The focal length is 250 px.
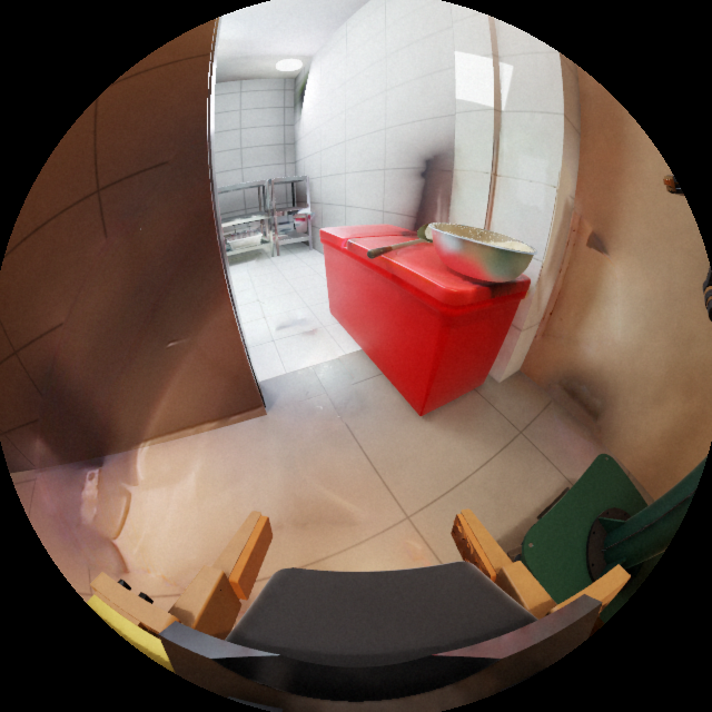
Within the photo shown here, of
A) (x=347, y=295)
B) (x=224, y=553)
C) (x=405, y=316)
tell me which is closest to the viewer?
(x=224, y=553)

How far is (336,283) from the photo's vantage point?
4.323ft

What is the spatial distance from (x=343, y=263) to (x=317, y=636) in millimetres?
1231

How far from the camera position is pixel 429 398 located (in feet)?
2.90

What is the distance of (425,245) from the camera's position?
966 millimetres

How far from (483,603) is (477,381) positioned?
1.15 metres

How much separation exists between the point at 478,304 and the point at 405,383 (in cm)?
44.0

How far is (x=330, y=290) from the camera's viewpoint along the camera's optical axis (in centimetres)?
144.3

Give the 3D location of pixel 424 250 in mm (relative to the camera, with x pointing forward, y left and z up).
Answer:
(882, -261, 402)

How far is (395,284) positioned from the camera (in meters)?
0.79

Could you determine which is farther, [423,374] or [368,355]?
[368,355]

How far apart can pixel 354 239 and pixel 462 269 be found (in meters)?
0.55

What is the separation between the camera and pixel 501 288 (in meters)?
0.66

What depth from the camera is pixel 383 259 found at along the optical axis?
0.80 m

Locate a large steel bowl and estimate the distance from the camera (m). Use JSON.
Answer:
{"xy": [462, 243], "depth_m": 0.569}

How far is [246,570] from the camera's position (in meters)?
0.05

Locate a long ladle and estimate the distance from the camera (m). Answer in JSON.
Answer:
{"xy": [425, 231], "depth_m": 1.050}

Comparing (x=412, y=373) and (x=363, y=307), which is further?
(x=363, y=307)

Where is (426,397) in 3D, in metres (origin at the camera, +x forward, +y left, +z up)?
(0.869, -0.253, -0.149)
